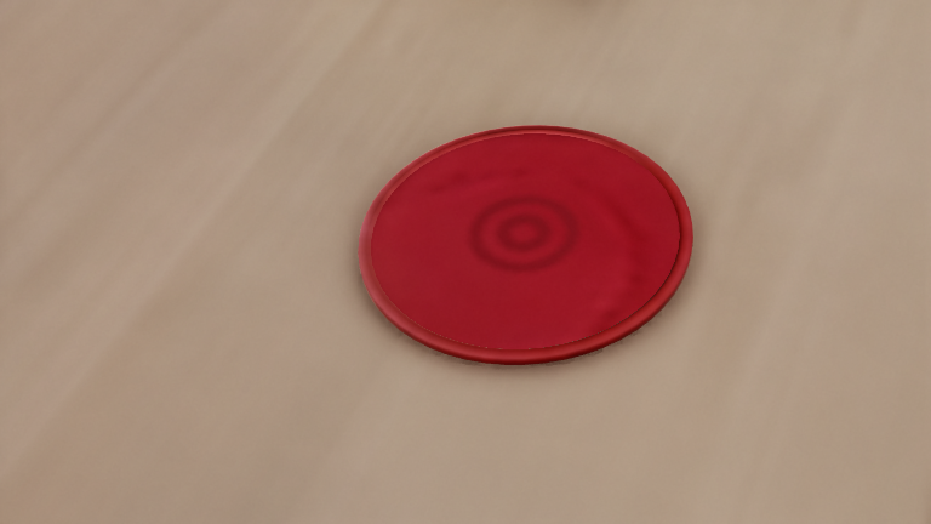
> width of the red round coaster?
The width across the red round coaster works out to 9.0 cm.
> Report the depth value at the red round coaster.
The red round coaster sits 36.6 cm from the camera.
